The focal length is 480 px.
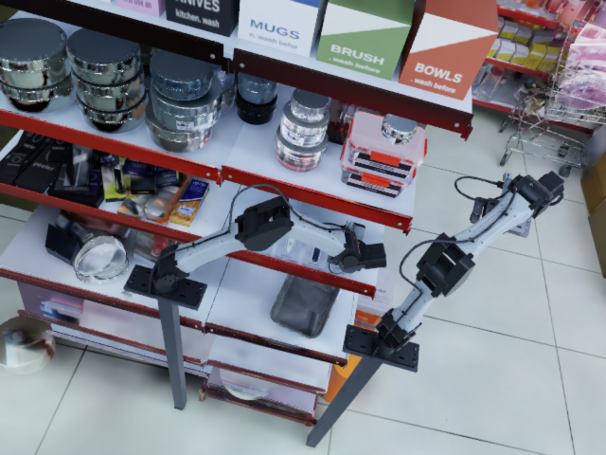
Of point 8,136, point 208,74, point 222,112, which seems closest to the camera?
point 208,74

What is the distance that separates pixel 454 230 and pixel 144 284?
2.27 metres

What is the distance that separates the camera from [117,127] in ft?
3.90

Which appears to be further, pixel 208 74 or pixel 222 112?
pixel 222 112

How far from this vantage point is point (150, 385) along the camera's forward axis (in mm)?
2220

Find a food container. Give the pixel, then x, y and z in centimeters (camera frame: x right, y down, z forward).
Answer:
[377,177], at (18.0, -12.0, 117.1)

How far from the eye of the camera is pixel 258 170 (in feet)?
4.00

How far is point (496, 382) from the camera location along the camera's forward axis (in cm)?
251.6

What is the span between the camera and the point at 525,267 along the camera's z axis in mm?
3013

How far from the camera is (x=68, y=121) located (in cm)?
121.2

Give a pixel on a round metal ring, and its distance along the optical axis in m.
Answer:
(99, 250), 1.751 m

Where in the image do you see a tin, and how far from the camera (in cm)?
(12, 96), 115.7 cm

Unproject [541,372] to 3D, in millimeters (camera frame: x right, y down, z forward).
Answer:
(1279, 776, 2596)

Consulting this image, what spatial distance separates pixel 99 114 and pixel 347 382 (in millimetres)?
1084

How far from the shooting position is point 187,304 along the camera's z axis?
1.31m

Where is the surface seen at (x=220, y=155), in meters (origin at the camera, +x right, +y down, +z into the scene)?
(-0.211, -0.182, 1.228)

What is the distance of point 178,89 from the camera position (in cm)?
105.8

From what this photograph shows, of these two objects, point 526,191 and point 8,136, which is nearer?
point 526,191

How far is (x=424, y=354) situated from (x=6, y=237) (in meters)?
2.29

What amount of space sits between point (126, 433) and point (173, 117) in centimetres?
157.4
